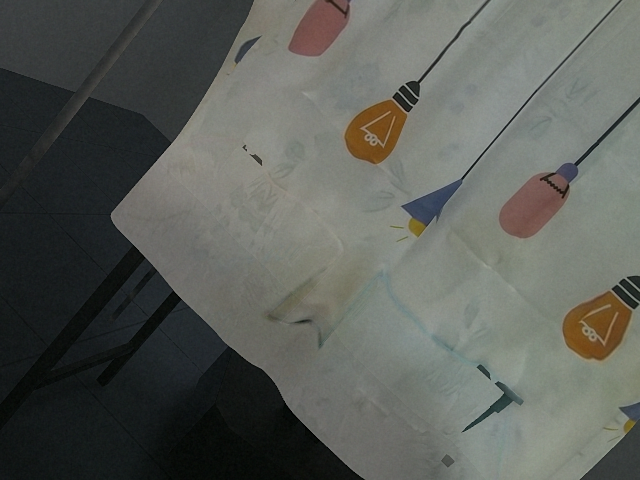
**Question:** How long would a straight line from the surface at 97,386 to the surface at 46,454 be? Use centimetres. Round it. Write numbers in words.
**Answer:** thirty-six centimetres

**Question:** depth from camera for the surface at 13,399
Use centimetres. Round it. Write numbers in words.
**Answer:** one hundred forty centimetres

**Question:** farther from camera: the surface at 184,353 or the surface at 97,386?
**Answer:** the surface at 184,353

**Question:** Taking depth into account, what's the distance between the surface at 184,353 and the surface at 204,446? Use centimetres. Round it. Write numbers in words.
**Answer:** seventy-two centimetres

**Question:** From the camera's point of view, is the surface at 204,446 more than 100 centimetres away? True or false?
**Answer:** true

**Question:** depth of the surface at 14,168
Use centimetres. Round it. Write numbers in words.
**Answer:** two hundred sixty-two centimetres

